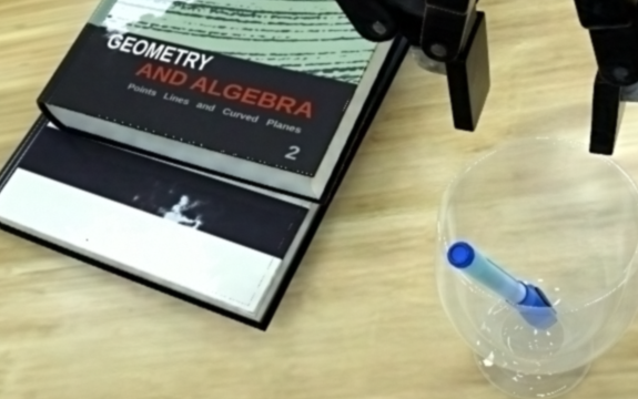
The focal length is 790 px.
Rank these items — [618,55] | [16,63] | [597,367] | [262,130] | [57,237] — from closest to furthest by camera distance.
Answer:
[618,55], [597,367], [262,130], [57,237], [16,63]

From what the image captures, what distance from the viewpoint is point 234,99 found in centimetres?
47.1

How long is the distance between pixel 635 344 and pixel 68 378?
0.319m

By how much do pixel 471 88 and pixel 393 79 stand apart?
273 mm

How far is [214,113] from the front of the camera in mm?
469

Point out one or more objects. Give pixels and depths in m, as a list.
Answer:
- marker [486, 270]: 0.299 m

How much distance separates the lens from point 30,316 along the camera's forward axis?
19.43 inches

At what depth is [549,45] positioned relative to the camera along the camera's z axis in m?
0.517

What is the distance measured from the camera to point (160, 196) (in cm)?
48.7

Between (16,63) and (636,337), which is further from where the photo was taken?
(16,63)

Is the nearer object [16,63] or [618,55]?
[618,55]

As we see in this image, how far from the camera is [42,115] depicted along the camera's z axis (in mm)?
544

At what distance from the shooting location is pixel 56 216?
0.495m

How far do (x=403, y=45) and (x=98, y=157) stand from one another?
214 mm

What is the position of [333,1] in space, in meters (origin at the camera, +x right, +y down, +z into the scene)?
(0.009, -0.121, 0.497)

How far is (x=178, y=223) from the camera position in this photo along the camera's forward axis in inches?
18.64

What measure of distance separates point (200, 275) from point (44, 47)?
0.274 m

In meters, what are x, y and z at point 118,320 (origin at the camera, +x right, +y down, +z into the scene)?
(-0.122, 0.074, 0.478)
